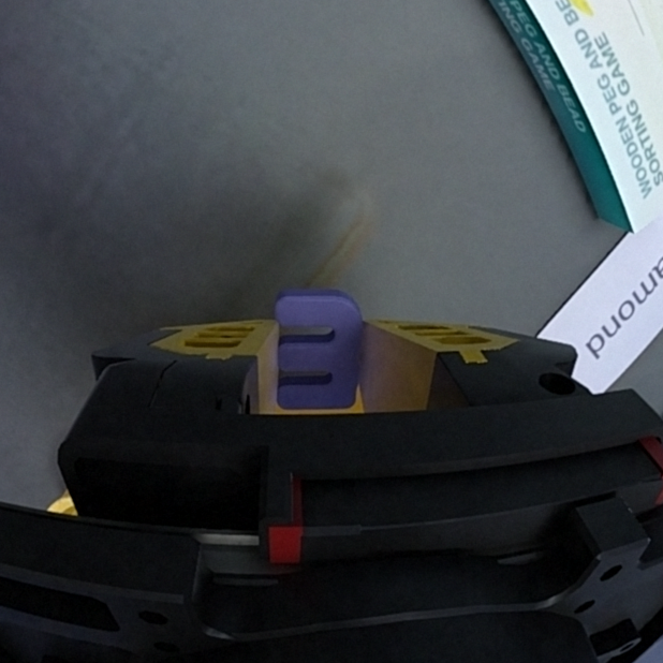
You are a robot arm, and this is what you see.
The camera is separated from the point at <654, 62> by 14.8 cm.
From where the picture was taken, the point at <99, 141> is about 17.4 cm away.
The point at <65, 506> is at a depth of 18.9 cm.
